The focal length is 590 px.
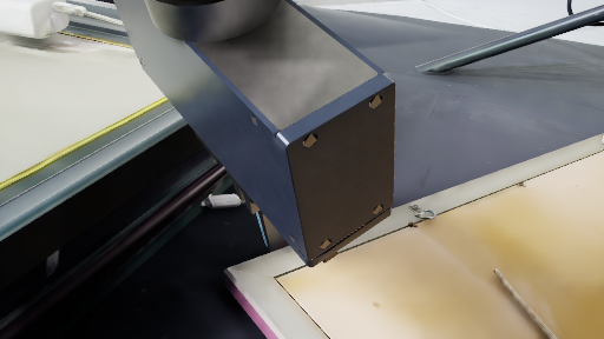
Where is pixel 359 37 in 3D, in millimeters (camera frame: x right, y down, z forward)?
(72, -168, 748)

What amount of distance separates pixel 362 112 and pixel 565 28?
520 millimetres

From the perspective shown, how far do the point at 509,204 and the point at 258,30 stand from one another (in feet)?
0.867

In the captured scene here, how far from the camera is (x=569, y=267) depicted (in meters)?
0.352

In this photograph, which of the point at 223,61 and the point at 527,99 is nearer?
the point at 223,61

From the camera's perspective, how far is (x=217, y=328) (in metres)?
0.306

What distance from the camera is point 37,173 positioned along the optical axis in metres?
0.293

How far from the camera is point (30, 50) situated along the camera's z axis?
0.457m

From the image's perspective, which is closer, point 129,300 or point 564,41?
point 129,300

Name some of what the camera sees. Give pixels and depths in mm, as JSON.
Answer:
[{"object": "black tripod stand", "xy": [453, 64], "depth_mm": 659}, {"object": "white cord", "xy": [510, 287], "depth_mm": 327}, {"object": "white charger cable", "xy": [81, 11], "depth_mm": 429}]

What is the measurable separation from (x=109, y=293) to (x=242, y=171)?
0.437 feet

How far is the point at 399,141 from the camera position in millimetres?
509

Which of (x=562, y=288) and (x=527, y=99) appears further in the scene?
(x=527, y=99)

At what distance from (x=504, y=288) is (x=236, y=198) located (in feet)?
0.587

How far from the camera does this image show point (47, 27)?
45.1cm

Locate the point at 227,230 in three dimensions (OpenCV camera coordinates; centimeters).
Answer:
(-4.8, 3.9, 38.1)

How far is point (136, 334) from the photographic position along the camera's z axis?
0.299 metres

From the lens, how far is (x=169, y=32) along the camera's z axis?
21.2 cm
